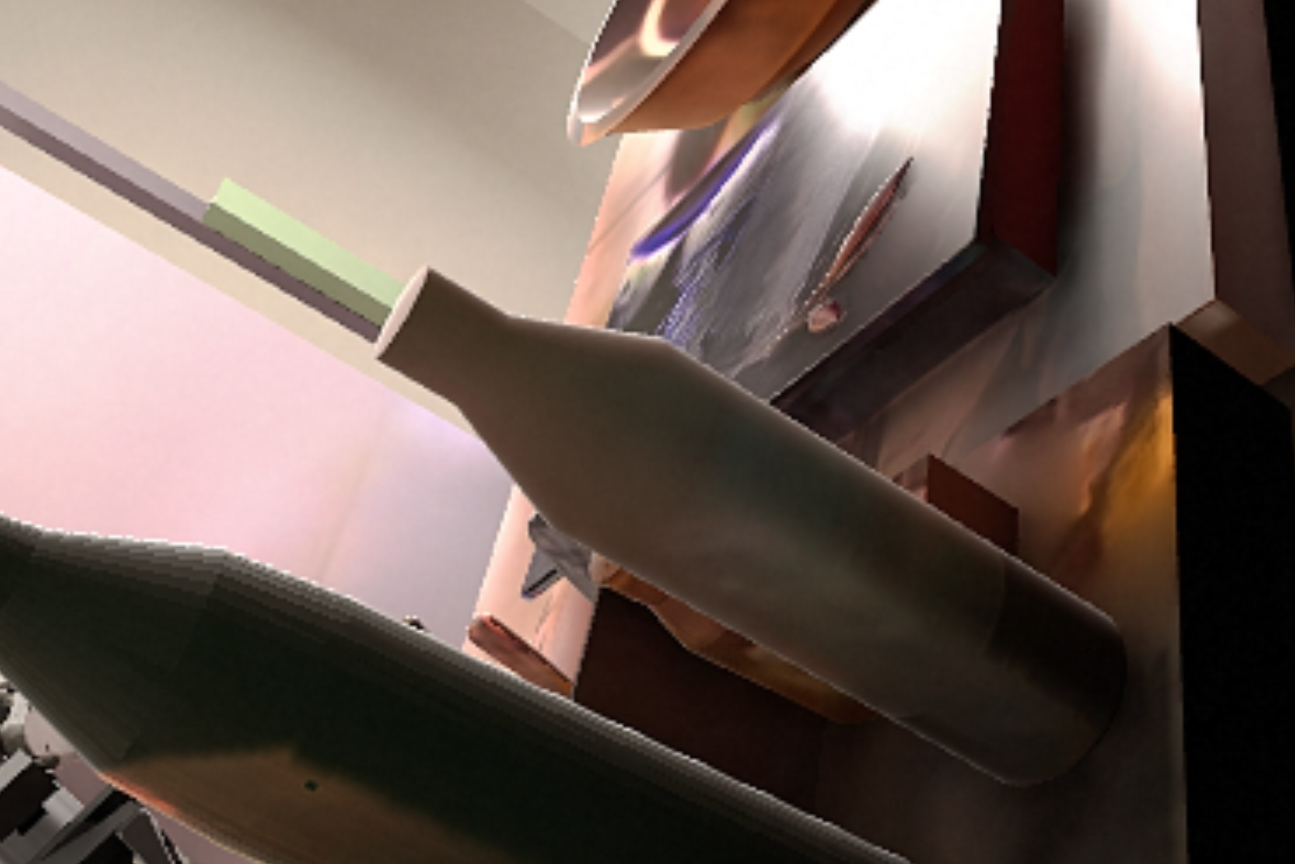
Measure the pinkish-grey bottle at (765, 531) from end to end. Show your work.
Real size ≈ 23.6 cm
Edges: (395, 301), (1101, 741)
Size in the image = √((1101 − 395)² + (741 − 301)²) = 832 px
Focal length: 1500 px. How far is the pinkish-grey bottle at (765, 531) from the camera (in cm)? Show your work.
Distance = focal length × real size ÷ size in the image = 1500 × 23.6 ÷ 832 = 42.5 cm
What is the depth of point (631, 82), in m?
1.179
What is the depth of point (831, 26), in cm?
101.3
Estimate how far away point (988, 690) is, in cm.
42.3
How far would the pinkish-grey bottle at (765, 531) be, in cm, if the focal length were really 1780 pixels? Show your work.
Distance = focal length × real size ÷ size in the image = 1780 × 23.6 ÷ 832 = 50.5 cm
